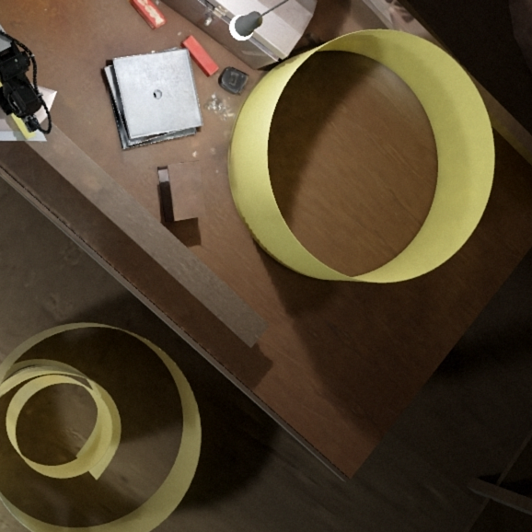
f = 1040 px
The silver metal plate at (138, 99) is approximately 0.2 m in width.
